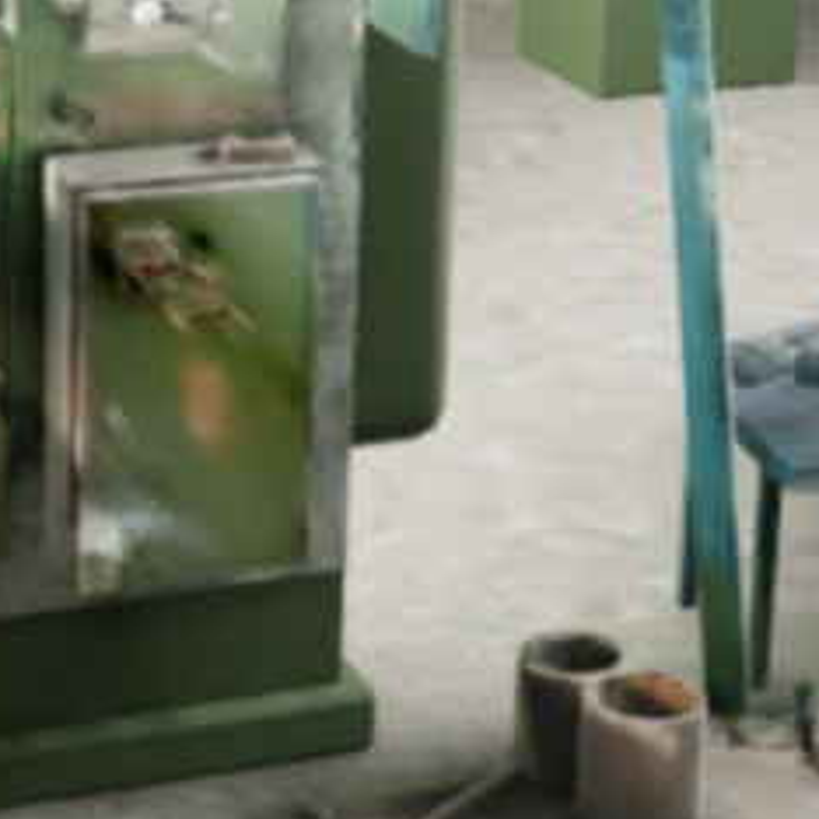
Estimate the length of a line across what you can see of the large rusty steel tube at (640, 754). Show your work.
Actual size ≈ 17.6 cm
Endpoints: (577, 750), (702, 758)
Apparent size = √((702 - 577)² + (758 - 750)²) = 125 px
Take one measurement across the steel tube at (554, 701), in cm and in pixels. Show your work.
Actual size ≈ 21.2 cm
Endpoints: (525, 760), (588, 634)
Apparent size = √((588 - 525)² + (760 - 634)²) = 141 px
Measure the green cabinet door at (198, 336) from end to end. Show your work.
Actual size ≈ 55.2 cm
Endpoints: (195, 580), (200, 186)
Apparent size = √((200 - 195)² + (580 - 186)²) = 394 px
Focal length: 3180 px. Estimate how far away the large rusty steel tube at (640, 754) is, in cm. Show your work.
Distance from the camera = focal length × actual size / apparent size = 3180 × 17.6 / 125 = 447.7 cm
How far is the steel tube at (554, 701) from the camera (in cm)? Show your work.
Distance from the camera = focal length × actual size / apparent size = 3180 × 21.2 / 141 = 478.1 cm
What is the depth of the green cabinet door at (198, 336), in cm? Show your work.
Distance from the camera = focal length × actual size / apparent size = 3180 × 55.2 / 394 = 445.5 cm
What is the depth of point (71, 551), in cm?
421.0
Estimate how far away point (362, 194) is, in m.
4.609
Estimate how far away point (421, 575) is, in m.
5.331
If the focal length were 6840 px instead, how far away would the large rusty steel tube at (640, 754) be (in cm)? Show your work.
Distance from the camera = focal length × actual size / apparent size = 6840 × 17.6 / 125 = 963.1 cm
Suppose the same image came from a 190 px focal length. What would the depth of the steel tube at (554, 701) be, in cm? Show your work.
Distance from the camera = focal length × actual size / apparent size = 190 × 21.2 / 141 = 28.6 cm
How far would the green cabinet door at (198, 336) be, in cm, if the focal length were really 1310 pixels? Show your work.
Distance from the camera = focal length × actual size / apparent size = 1310 × 55.2 / 394 = 183.5 cm
